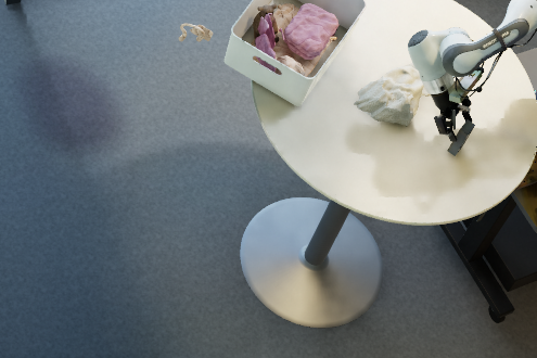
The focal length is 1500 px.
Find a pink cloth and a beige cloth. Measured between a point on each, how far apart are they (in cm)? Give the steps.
Pink cloth: pixel (311, 26), depth: about 461.6 cm
Beige cloth: pixel (392, 98), depth: about 456.3 cm
Offset across the image: about 32.5 cm
Depth offset = 461.6 - 456.3 = 5.3 cm
Total distance = sqrt(offset across the image^2 + depth offset^2) = sqrt(32.5^2 + 5.3^2) = 32.9 cm
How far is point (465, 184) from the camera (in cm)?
448.6
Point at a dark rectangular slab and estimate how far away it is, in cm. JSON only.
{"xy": [452, 150], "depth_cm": 452.1}
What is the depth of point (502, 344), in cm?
546.6
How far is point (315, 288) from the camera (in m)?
5.433
